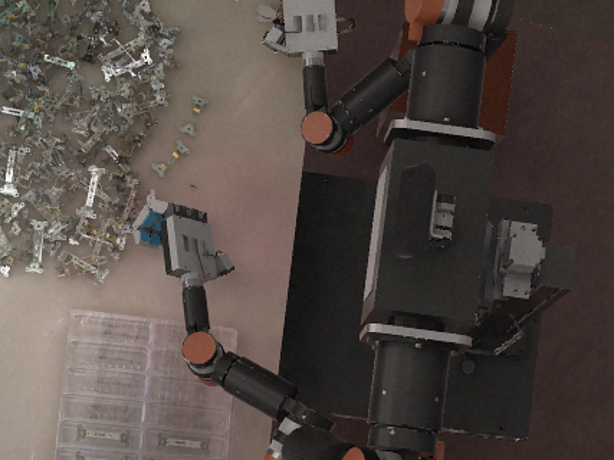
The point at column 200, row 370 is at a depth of 4.29 meters.
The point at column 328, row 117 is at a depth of 4.42 meters.
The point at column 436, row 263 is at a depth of 3.95 meters.
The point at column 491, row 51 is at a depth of 4.22 meters.
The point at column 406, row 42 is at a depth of 5.02 meters.
